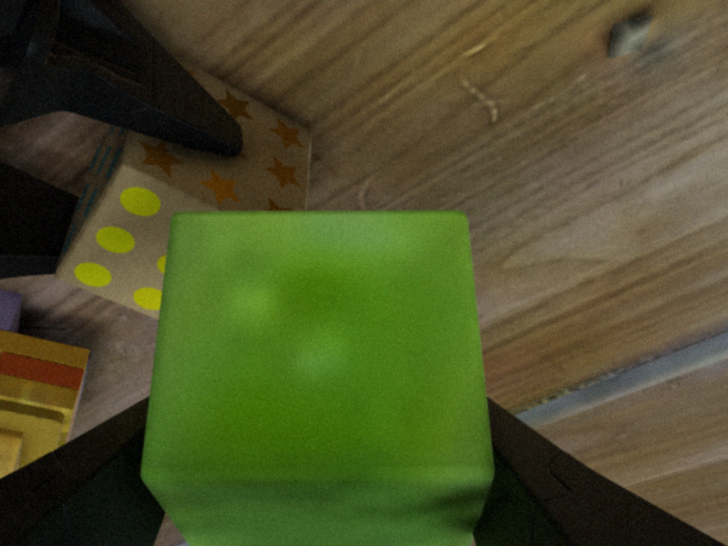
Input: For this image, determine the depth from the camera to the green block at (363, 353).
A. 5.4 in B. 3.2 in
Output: A
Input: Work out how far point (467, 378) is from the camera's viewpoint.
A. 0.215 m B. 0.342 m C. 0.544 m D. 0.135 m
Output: D
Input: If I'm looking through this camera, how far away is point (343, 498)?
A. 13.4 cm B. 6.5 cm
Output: A
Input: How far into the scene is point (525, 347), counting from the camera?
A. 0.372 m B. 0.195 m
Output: A
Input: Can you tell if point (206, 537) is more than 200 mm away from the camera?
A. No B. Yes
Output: A
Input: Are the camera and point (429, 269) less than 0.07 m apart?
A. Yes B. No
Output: B
